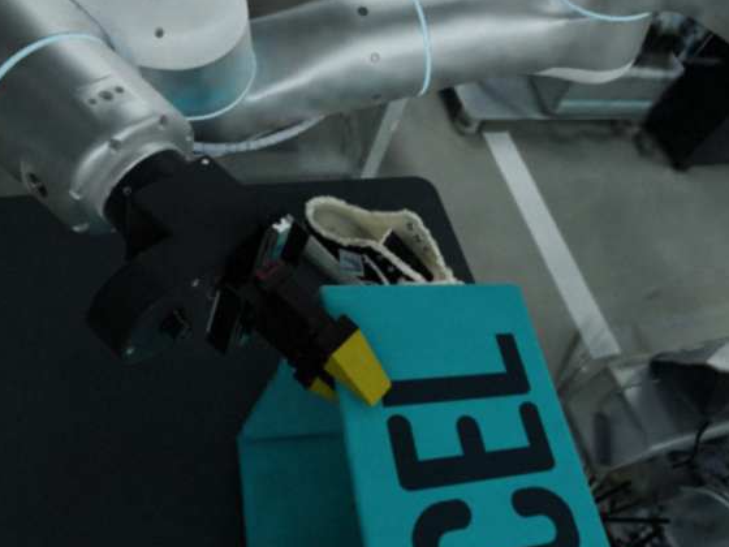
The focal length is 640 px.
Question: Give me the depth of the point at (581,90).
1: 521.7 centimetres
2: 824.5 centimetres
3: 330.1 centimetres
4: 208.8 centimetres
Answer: 4

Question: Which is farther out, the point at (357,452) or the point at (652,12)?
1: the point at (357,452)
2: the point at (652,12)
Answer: 2

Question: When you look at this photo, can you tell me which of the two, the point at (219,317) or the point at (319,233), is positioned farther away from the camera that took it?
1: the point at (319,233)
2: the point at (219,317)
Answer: 1

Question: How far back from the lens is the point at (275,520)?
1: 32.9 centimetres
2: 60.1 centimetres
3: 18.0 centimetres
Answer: 2

